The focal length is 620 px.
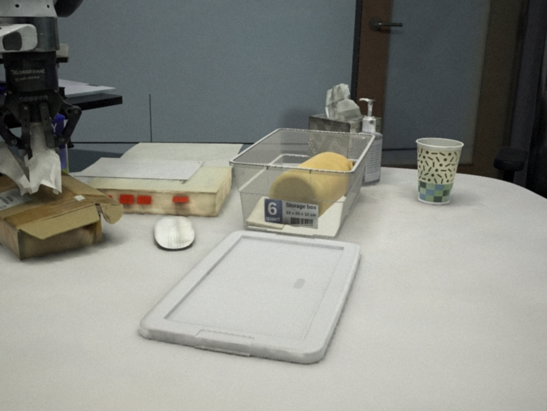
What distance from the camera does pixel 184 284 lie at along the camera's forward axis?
0.775 m

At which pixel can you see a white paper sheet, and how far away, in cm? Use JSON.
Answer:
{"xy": [126, 169], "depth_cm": 120.1}

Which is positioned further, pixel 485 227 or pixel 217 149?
pixel 217 149

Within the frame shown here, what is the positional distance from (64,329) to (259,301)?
0.222 m

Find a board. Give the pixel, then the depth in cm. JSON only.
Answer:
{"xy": [91, 89], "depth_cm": 151.0}

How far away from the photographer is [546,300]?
0.787 m

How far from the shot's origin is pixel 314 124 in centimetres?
134.1

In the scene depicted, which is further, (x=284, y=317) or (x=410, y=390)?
(x=284, y=317)

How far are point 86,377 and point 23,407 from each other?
2.53 inches

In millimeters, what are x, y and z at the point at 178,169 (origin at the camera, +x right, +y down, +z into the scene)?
(-184, -70, 1208)

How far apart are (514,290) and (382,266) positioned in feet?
0.580

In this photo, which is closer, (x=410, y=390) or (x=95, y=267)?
(x=410, y=390)

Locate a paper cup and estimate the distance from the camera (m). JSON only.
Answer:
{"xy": [443, 157], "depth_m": 1.144}

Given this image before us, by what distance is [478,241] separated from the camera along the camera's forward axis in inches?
38.98

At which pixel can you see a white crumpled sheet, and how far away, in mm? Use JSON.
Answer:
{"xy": [39, 169], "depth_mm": 941}

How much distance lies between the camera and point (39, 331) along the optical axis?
2.229 feet

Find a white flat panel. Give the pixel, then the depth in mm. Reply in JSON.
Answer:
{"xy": [247, 281], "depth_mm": 800}

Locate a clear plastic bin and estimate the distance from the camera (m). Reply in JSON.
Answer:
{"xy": [296, 198], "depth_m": 0.973}

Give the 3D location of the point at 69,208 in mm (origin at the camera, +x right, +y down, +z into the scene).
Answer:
(-297, 4, 908)

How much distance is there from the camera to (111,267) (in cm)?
85.4

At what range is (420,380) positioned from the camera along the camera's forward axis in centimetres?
60.6

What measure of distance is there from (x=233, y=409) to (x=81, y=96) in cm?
109.0

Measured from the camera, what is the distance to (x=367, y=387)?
0.592 m
